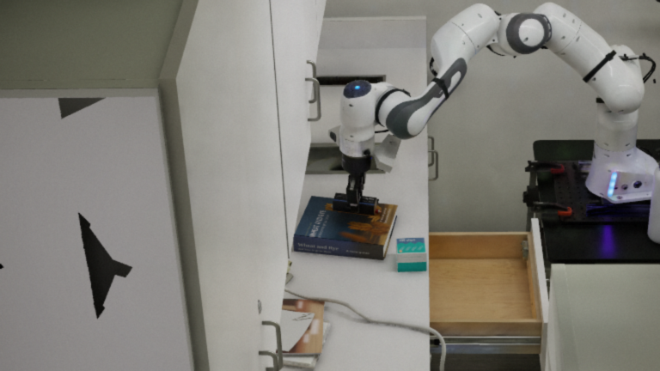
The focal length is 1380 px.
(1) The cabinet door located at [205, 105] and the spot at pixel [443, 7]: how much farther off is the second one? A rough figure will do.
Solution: 2.7 m.
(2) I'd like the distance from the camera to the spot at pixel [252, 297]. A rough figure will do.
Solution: 2.1 m.
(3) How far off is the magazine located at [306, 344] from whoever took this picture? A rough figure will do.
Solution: 3.2 m.
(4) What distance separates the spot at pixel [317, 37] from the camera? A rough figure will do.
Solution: 3.4 m.
